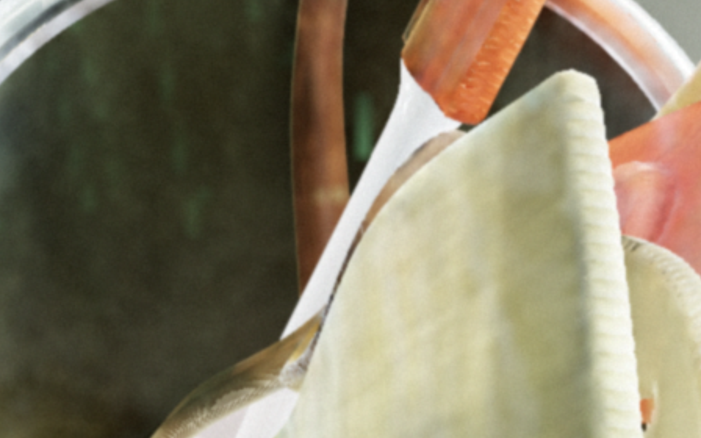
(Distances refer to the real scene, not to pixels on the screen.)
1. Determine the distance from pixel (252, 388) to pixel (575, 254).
18.9 centimetres.
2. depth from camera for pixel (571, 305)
15.1 centimetres.
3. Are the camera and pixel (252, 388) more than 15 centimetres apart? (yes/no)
Yes.
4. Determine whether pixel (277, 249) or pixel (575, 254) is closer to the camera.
Pixel (575, 254).
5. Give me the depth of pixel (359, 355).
21.2 centimetres.
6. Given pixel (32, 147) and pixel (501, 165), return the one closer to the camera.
Pixel (501, 165).
